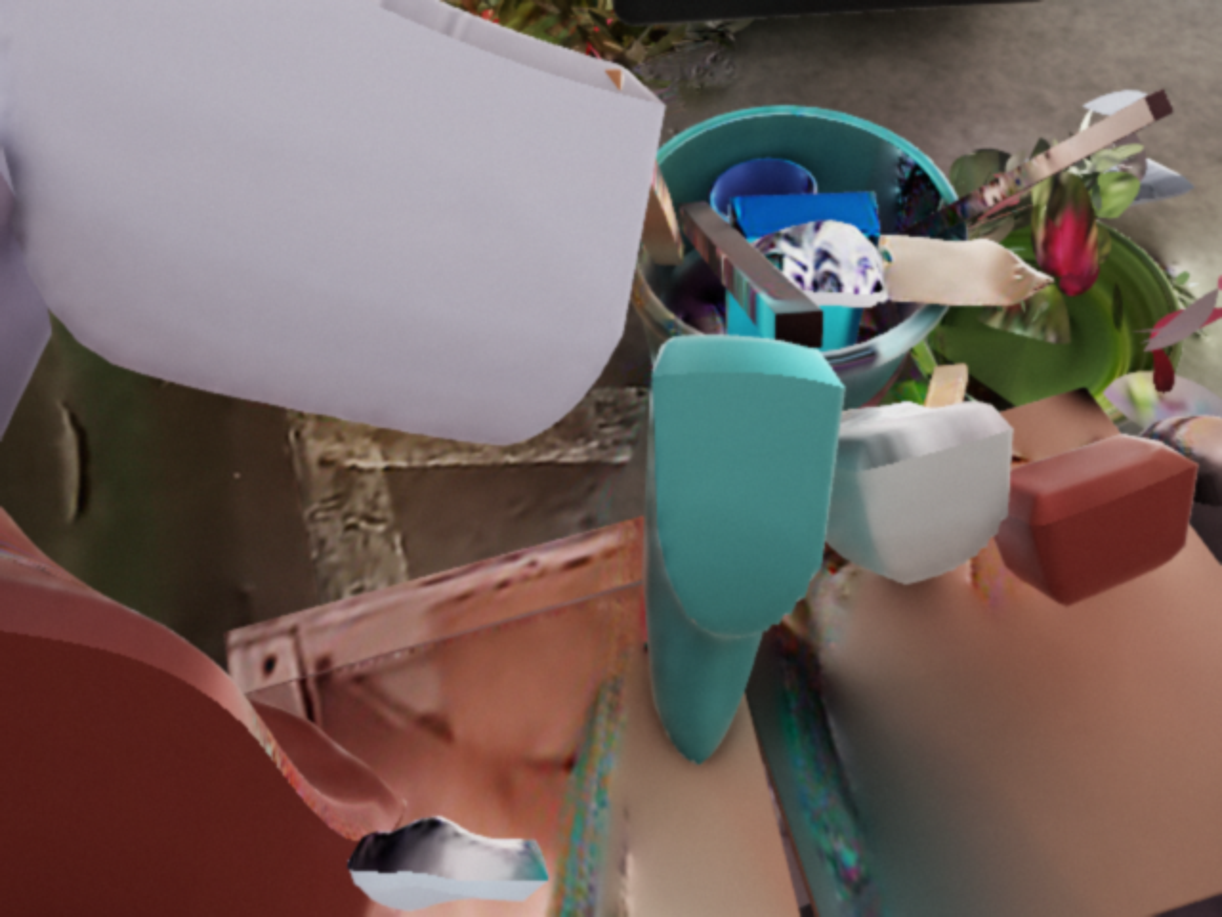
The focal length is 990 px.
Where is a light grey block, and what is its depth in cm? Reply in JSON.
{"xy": [930, 469], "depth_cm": 52.8}
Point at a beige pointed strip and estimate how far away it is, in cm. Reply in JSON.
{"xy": [959, 276], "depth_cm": 68.6}
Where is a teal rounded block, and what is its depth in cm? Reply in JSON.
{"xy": [730, 570], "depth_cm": 43.2}
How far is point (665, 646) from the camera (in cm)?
54.4
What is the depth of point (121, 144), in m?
0.284
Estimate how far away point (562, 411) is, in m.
0.389
